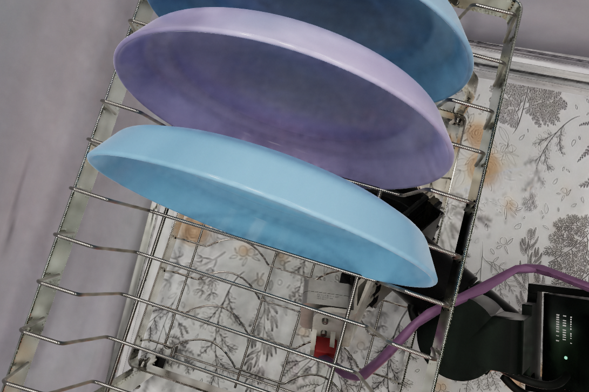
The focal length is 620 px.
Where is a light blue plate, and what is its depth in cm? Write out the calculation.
Location: (155, 156)
Opposite edges: (103, 142), (429, 251)
Span in the image = √((429 − 103)² + (251 − 142)²) = 344 px
Physical span ≈ 16.2 cm
Distance = focal length × physical span ÷ span in the image = 620 × 16.2 ÷ 344 = 29.2 cm
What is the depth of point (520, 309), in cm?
70.8
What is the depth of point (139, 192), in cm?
40.5
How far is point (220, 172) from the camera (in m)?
0.26
